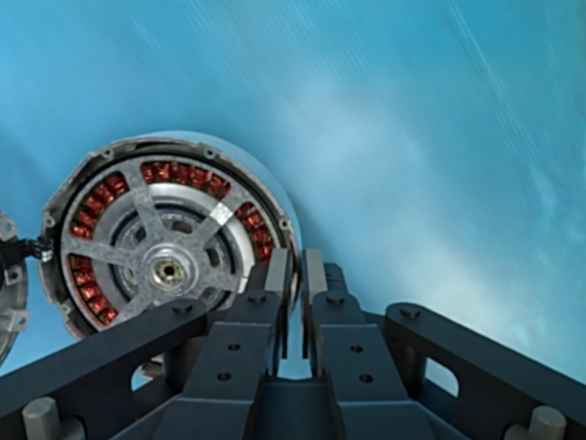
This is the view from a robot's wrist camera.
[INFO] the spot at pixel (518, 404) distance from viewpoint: 81 mm
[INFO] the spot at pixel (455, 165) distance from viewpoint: 191 mm
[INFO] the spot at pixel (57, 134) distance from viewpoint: 186 mm
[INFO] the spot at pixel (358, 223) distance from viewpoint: 198 mm
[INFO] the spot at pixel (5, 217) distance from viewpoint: 150 mm
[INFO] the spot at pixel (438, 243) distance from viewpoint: 201 mm
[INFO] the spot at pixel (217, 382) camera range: 74 mm
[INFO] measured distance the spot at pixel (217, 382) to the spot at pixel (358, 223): 134 mm
